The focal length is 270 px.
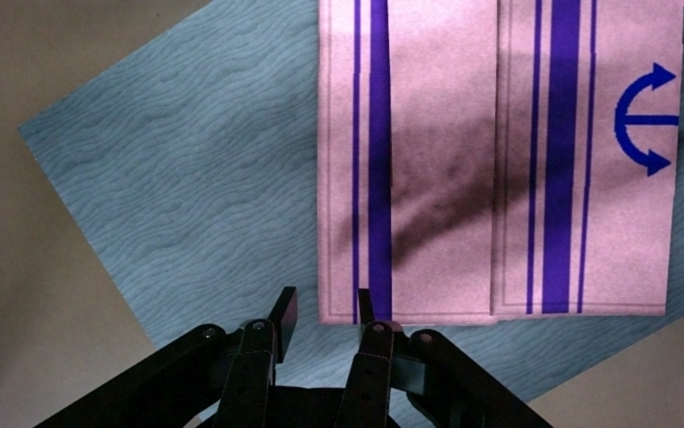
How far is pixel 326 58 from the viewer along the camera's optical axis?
0.185m

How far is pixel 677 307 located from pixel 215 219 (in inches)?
13.14

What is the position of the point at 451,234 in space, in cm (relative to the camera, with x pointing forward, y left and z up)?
(18.0, -7.2, -1.3)

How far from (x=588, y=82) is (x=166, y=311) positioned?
1.084 ft

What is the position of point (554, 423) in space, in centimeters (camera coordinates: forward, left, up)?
(28.8, -22.4, -22.2)

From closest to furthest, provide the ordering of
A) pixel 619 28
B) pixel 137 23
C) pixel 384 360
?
pixel 384 360 → pixel 619 28 → pixel 137 23

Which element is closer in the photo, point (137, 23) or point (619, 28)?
point (619, 28)

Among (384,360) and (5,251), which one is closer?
(384,360)

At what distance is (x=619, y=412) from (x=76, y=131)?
55.8 centimetres

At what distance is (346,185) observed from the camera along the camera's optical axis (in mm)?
188

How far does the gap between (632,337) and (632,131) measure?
0.471 feet

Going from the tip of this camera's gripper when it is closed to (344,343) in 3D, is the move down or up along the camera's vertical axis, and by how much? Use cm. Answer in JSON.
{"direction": "down", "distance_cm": 4.2}

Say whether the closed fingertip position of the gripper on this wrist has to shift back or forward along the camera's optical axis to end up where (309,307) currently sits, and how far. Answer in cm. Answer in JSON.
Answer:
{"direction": "forward", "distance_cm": 3.8}

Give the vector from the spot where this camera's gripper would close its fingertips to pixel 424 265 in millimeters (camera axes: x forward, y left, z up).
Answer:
(22, -63, 18)

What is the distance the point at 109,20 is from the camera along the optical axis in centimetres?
27.8

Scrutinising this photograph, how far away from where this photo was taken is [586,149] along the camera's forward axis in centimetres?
18.0

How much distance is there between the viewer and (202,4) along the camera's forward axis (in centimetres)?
27.6

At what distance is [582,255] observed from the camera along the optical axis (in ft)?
0.601

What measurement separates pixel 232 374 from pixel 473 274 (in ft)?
0.514

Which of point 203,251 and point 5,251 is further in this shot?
point 5,251

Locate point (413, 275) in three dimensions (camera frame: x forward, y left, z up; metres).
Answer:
(0.181, -0.048, -0.041)

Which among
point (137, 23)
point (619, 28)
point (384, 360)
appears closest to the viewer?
point (384, 360)

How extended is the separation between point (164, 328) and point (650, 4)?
39.6 cm

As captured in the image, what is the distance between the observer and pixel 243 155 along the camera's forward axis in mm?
193

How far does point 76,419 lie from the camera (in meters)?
0.070

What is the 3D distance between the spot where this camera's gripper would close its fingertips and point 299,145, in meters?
0.107

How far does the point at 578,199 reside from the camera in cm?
18.2
